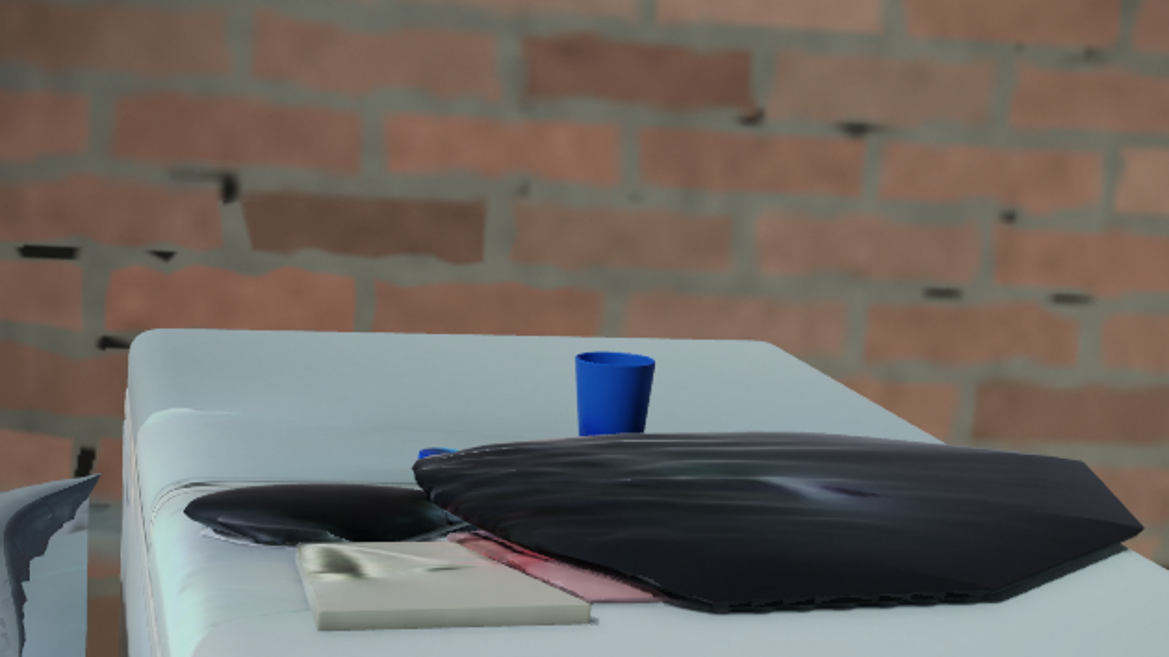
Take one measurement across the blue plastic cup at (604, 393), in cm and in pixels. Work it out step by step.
Physical size: about 4.9 cm
Endpoints: (577, 393), (651, 393)
Size in the image = 651 - 577 = 74 px
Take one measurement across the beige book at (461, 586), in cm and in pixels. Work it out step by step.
Physical size: about 12.3 cm
Endpoints: (304, 586), (552, 586)
Size in the image = 552 - 304 = 248 px
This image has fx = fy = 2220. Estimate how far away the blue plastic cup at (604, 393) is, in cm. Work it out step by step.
Depth = focal length * physical size / size in the image = 2220 * 4.9 / 74 = 147.0 cm
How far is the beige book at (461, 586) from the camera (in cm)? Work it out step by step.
Depth = focal length * physical size / size in the image = 2220 * 12.3 / 248 = 110.1 cm
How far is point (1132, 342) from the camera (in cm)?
227.0
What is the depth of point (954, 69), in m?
2.179
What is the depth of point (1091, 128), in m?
2.218
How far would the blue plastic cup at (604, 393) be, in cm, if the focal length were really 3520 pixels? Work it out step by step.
Depth = focal length * physical size / size in the image = 3520 * 4.9 / 74 = 233.1 cm
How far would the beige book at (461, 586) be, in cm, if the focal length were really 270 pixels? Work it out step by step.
Depth = focal length * physical size / size in the image = 270 * 12.3 / 248 = 13.4 cm
